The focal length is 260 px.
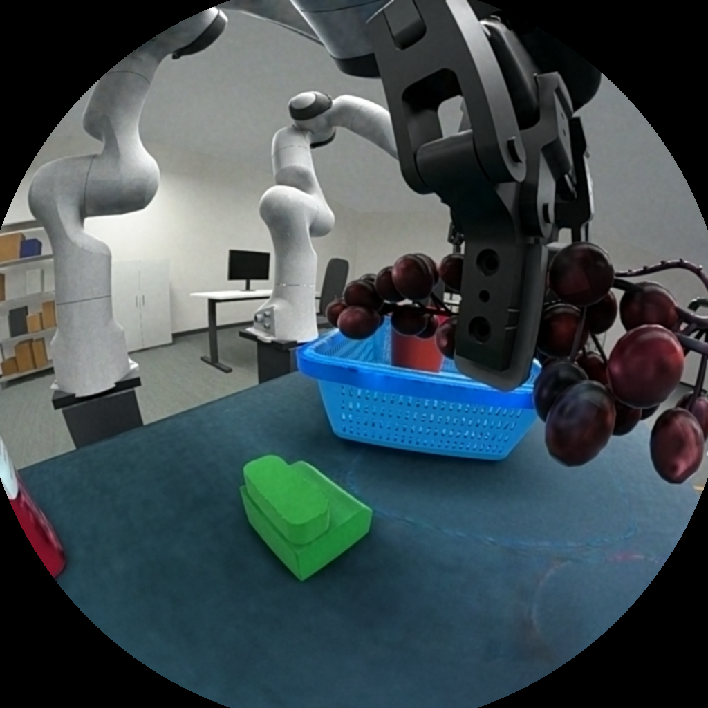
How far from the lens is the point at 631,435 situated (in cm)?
23.8

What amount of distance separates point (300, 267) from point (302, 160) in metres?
0.299

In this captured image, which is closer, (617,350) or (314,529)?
(617,350)

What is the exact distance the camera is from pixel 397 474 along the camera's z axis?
0.219 metres

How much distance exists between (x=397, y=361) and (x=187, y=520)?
35.8 cm

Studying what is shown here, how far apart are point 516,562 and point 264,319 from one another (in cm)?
68.7

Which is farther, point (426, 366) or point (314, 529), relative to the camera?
point (426, 366)

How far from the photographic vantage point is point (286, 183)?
566 mm

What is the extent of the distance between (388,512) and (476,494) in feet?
0.276

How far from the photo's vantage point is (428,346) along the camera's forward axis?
1.258 feet

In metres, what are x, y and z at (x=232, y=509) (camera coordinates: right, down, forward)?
(-0.093, 0.119, 0.158)

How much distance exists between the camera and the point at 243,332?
682 millimetres

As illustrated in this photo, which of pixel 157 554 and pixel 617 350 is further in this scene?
pixel 157 554

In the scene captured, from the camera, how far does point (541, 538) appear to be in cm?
12.8

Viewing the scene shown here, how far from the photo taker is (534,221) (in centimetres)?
4.0

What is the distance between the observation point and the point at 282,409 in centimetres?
32.1

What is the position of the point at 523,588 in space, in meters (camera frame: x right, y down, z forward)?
(0.110, 0.153, 0.092)
